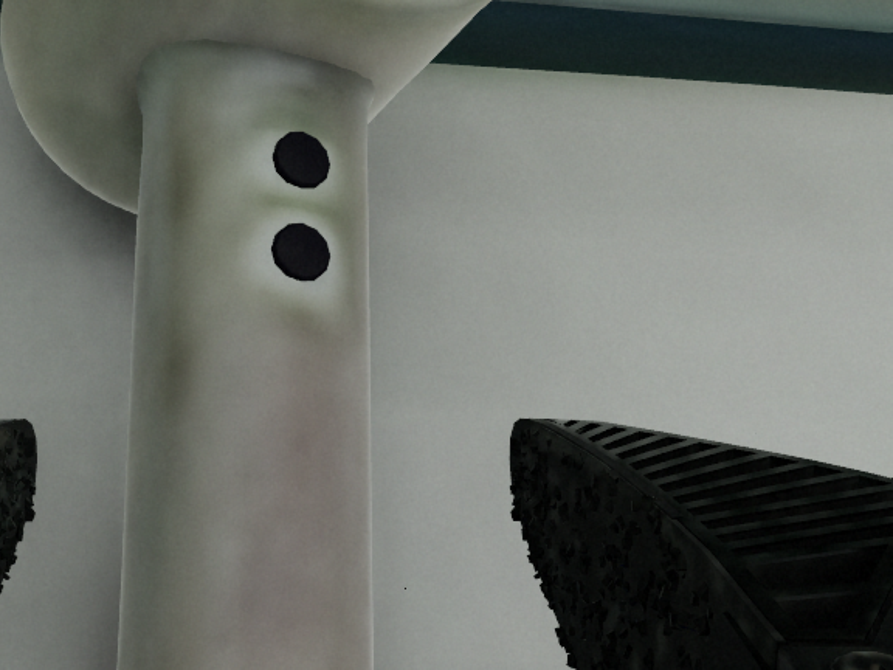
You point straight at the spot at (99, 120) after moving 1.3 in to the left and 1.2 in up.
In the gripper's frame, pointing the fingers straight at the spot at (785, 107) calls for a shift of 5.1 in to the right and 0.9 in up.
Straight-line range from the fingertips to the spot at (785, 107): 9.8 in.
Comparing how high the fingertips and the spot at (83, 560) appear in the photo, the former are higher.
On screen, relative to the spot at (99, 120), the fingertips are lower.
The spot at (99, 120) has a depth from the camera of 10.0 in.
